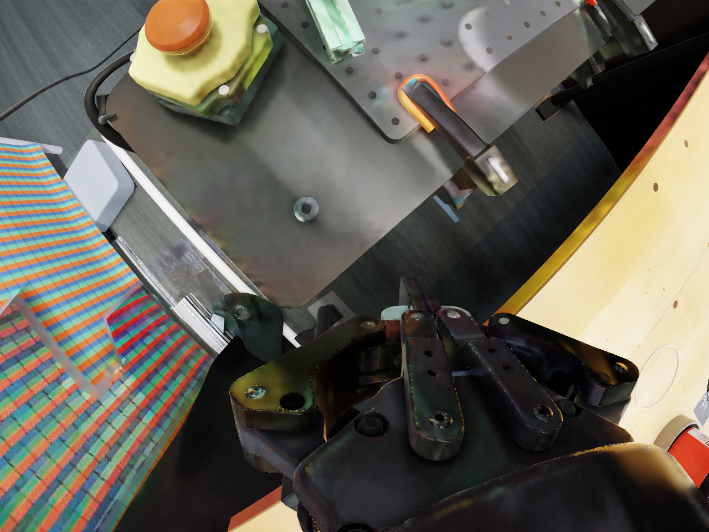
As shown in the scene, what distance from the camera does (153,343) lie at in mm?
817

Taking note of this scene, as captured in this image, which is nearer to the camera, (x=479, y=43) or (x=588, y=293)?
(x=479, y=43)

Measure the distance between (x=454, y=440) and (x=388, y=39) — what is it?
0.264 m

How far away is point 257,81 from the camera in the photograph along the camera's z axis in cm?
23.7

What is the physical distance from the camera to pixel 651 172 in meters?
0.261

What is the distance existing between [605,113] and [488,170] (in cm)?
117.9

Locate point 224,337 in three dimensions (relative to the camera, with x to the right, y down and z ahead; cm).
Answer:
(-40.4, 22.3, 107.3)

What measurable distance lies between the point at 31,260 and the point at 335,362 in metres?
0.876

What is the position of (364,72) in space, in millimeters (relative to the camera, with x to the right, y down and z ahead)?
(7, -140, 238)

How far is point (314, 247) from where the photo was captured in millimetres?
270

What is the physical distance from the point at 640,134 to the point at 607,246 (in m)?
1.052

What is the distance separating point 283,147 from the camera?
0.841ft

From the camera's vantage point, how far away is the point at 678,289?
0.931 feet

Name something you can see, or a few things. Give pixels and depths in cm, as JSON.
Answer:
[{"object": "stop button", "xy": [194, 70], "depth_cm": 18.5}, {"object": "washer", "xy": [312, 213], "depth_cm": 26.3}]

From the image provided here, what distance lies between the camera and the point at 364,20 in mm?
231

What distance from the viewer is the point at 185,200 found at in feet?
0.846

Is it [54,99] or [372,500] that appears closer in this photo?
[372,500]

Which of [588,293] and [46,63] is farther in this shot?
[46,63]
